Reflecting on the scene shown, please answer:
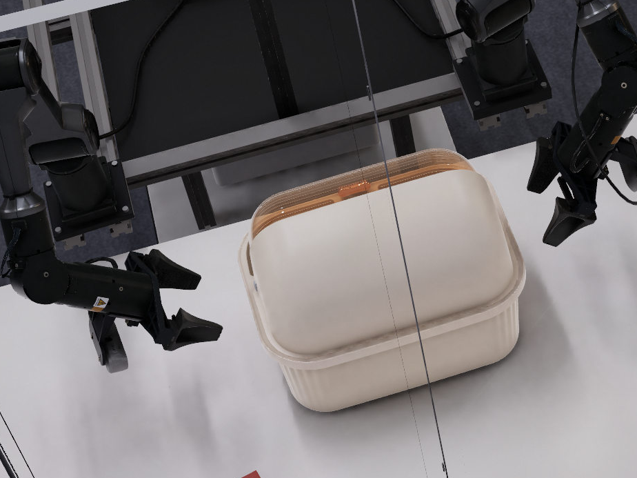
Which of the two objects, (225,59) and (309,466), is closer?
(309,466)

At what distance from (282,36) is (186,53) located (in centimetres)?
14.9

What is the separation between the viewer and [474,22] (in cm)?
249.0

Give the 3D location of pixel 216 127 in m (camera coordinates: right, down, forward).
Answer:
(-0.150, -0.162, 2.727)

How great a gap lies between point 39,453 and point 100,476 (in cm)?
9.7

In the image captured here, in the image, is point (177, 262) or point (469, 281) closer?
point (469, 281)

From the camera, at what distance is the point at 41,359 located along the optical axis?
2550mm

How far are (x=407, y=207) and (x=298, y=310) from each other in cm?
18.3

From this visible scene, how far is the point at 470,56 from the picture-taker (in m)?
2.641

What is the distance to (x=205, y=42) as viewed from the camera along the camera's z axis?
284.7 centimetres

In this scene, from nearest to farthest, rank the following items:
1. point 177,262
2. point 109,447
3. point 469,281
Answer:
point 469,281
point 109,447
point 177,262

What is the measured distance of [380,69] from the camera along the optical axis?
9.017ft

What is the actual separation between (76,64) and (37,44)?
3.775ft

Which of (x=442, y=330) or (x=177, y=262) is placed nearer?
(x=442, y=330)

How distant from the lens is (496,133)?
3.695 m

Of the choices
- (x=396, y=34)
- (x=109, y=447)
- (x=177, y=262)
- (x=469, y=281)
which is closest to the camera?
(x=469, y=281)

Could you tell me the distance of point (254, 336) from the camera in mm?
2513

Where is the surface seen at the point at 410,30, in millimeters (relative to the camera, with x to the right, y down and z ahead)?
(138, -312, 2790)

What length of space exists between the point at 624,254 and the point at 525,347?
19.8 cm

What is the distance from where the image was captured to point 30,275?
2242 millimetres

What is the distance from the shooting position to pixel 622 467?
90.09 inches

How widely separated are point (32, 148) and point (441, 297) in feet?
1.981

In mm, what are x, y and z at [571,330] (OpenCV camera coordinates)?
(332, 120, 2433)
